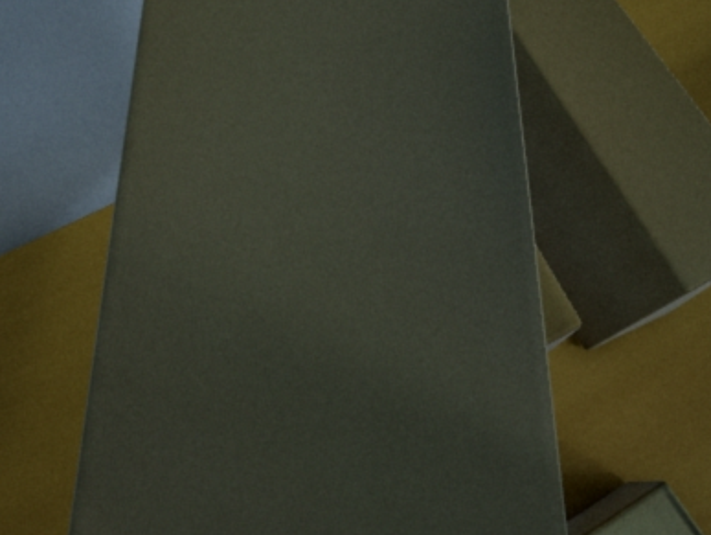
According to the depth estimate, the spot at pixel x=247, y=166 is 10.1 cm from the camera.
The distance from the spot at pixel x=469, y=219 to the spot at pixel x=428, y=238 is 0.7 cm.
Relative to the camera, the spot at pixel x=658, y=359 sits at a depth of 37.1 cm.
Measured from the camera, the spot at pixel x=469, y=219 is 9.9 cm away.
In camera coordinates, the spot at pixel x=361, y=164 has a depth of 10.1 cm.
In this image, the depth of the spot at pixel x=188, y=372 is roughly 9.1 cm.
